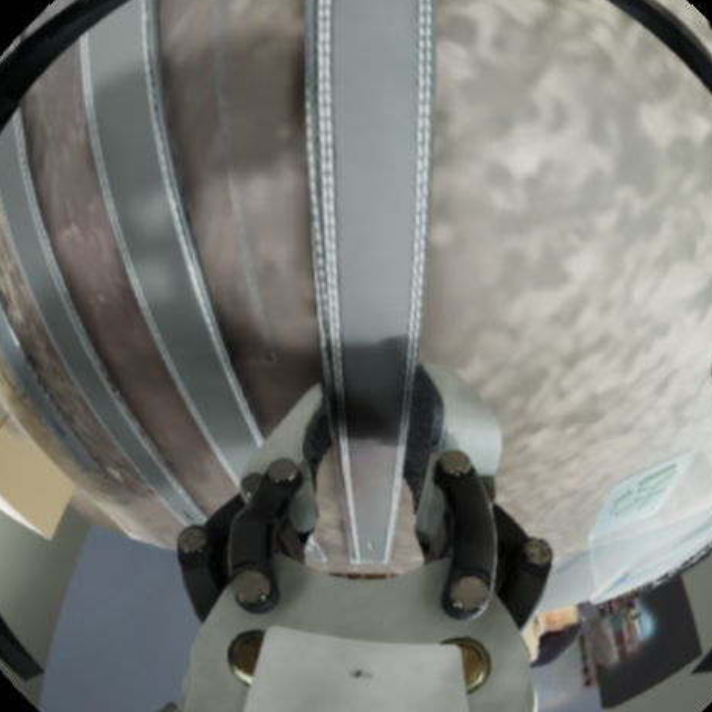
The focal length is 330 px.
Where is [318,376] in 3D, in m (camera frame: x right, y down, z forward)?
(-0.015, 0.008, 0.134)

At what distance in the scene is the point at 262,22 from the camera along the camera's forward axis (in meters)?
0.057

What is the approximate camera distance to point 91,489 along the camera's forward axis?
23.4cm

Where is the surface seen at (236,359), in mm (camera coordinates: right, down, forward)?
(-49, 1, 130)

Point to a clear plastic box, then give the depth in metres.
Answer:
(645, 514), 0.151 metres

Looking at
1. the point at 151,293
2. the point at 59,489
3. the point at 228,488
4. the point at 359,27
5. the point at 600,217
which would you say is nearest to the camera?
the point at 359,27

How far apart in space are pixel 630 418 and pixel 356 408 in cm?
16.0

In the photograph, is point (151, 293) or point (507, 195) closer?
point (507, 195)

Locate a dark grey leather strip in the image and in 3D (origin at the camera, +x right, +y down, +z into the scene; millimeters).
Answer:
[7, 332], at (-213, -16, 121)

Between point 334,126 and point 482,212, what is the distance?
0.167ft

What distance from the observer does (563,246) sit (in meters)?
0.094

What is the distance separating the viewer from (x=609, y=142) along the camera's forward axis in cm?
6.9

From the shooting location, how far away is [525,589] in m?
0.057

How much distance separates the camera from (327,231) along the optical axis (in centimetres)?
9.2

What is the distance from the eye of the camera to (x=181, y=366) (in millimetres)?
129

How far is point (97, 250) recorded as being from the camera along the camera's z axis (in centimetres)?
10.1

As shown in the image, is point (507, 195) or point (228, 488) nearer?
point (507, 195)

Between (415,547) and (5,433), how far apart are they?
4.282 feet

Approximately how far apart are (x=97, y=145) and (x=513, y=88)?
13.4cm
